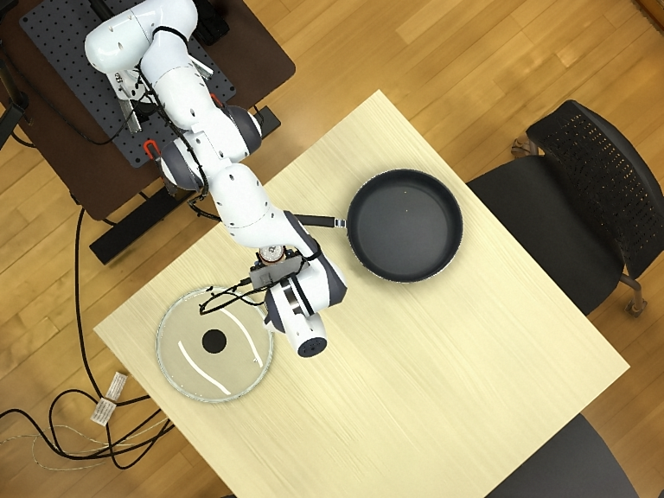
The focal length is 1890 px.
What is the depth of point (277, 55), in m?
4.482
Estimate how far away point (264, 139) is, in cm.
531.2
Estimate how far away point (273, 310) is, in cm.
408.0
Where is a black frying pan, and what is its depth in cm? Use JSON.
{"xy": [419, 233], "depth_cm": 455.1}
